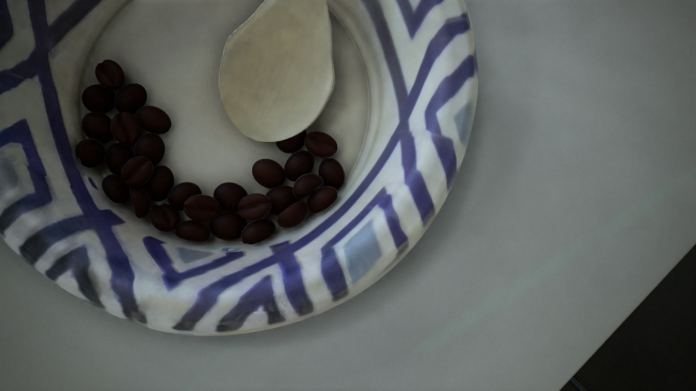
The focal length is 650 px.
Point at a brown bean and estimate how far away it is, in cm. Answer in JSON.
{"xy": [319, 199], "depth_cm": 20.9}
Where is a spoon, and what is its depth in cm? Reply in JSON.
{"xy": [271, 48], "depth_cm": 21.2}
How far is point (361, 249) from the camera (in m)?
0.179
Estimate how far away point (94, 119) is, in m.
0.210
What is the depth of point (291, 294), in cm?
17.6
